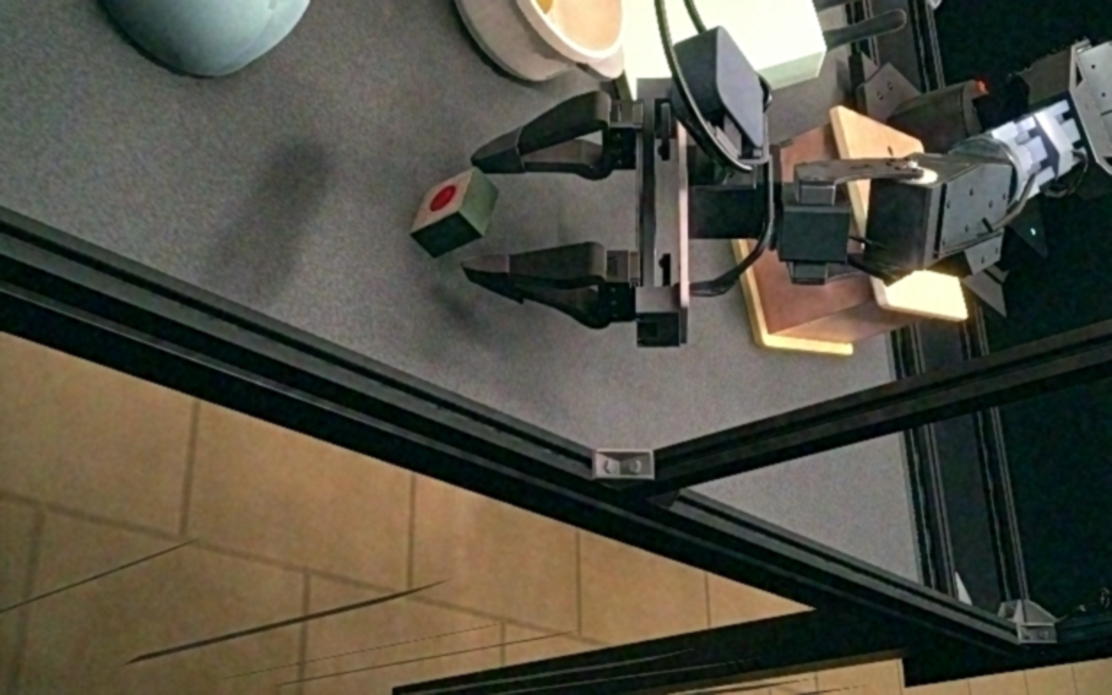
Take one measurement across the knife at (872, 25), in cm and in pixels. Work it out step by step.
Real span ≈ 5.7 cm
Edge pixels: (824, 41), (906, 15)
Span in the image = sqrt((906 - 824)^2 + (41 - 15)^2) = 86 px
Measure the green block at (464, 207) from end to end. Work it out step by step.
Real span ≈ 5.4 cm
Edge pixels: (409, 235), (499, 191)
Span in the image = sqrt((499 - 409)^2 + (235 - 191)^2) = 100 px
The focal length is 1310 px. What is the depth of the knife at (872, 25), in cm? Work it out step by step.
Depth = focal length * real span / span in the image = 1310 * 5.7 / 86 = 86.8 cm
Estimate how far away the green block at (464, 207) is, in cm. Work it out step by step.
Depth = focal length * real span / span in the image = 1310 * 5.4 / 100 = 70.7 cm
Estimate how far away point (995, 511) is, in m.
1.233
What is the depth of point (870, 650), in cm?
121.7
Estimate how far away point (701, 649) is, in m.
1.337
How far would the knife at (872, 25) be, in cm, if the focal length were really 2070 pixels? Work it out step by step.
Depth = focal length * real span / span in the image = 2070 * 5.7 / 86 = 137.2 cm
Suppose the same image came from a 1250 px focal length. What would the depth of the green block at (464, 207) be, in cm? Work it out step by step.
Depth = focal length * real span / span in the image = 1250 * 5.4 / 100 = 67.5 cm
